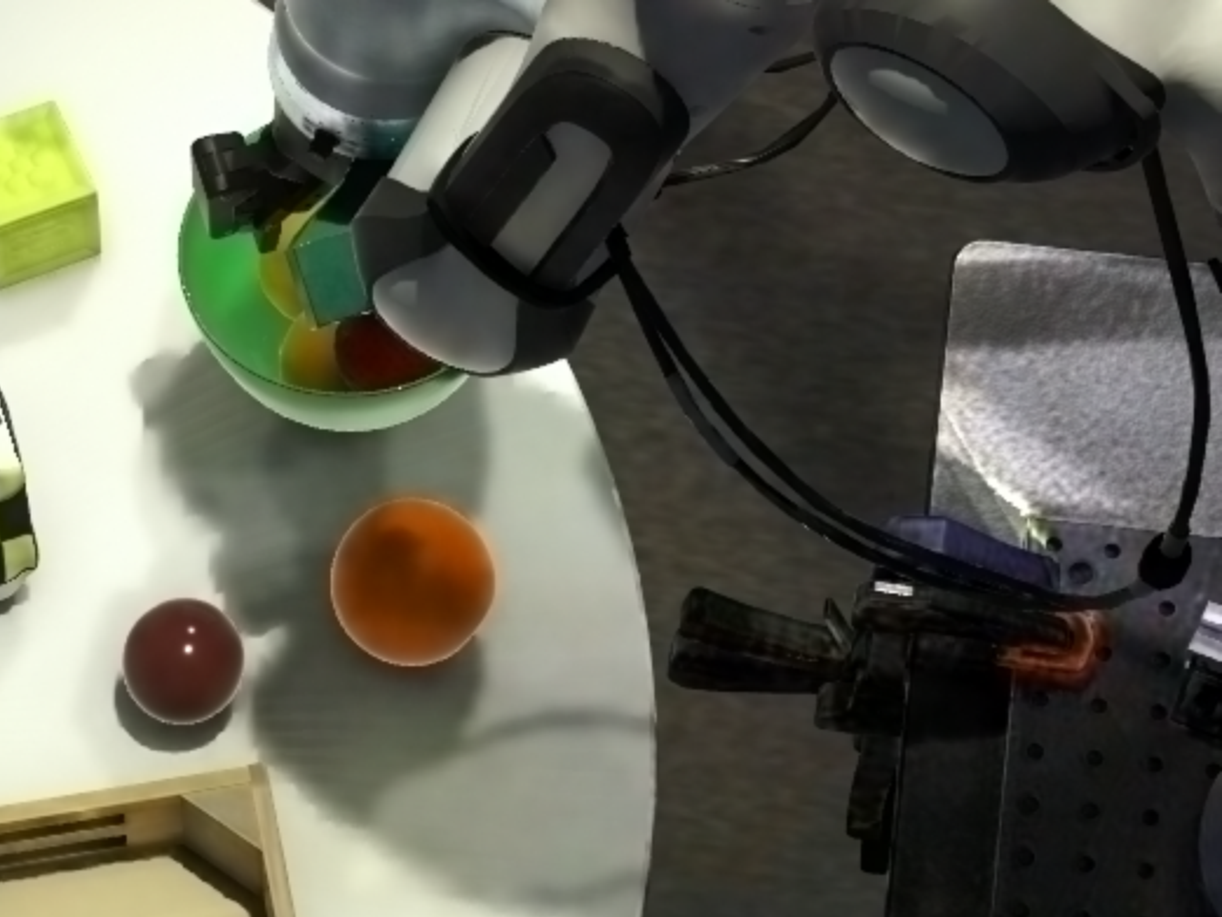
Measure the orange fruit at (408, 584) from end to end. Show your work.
Physical size: about 7.2 cm
Endpoints: (353, 640), (470, 523)
Size in the image = sqrt((470 - 353)^2 + (640 - 523)^2) = 165 px
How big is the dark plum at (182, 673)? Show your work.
Physical size: about 5.5 cm
Endpoints: (182, 598), (182, 724)
Size in the image = 724 - 598 = 126 px
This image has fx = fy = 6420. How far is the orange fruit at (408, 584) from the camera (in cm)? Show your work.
Distance = focal length * physical size / size in the image = 6420 * 7.2 / 165 = 280.1 cm
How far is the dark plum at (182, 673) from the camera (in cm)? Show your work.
Distance = focal length * physical size / size in the image = 6420 * 5.5 / 126 = 280.2 cm
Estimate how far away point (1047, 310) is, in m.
2.86
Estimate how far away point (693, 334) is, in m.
3.77
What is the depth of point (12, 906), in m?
2.76
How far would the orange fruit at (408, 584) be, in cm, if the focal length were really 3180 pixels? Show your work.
Distance = focal length * physical size / size in the image = 3180 * 7.2 / 165 = 138.8 cm
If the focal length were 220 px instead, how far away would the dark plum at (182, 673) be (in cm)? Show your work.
Distance = focal length * physical size / size in the image = 220 * 5.5 / 126 = 9.6 cm
